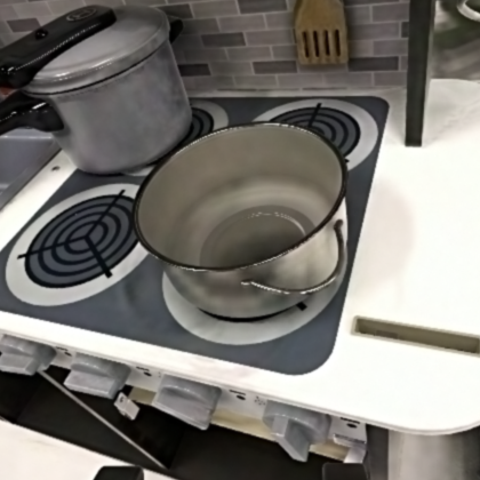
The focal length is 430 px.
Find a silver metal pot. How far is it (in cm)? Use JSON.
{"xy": [244, 245], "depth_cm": 27.7}
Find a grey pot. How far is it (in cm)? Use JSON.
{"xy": [138, 119], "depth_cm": 33.4}
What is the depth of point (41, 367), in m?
0.324
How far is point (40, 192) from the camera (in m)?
0.368
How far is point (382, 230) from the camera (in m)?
0.267
